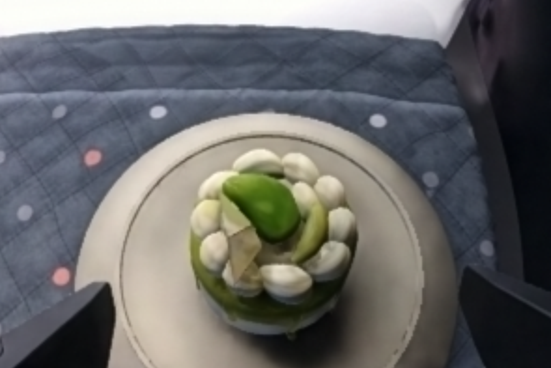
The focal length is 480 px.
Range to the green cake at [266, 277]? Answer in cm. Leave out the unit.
16
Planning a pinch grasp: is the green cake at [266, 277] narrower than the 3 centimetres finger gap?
No.
